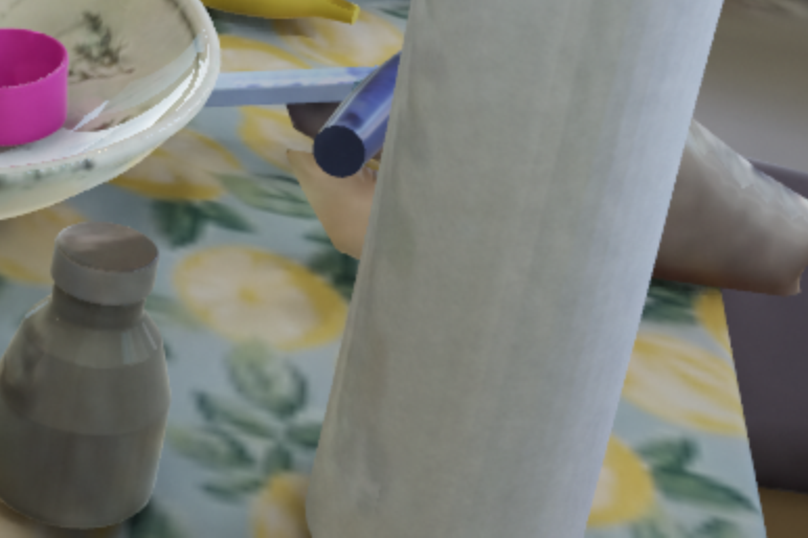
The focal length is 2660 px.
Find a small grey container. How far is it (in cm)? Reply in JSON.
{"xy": [57, 417], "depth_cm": 91.7}
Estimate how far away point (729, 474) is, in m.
1.04
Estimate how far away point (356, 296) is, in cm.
92.5
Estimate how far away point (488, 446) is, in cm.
89.4
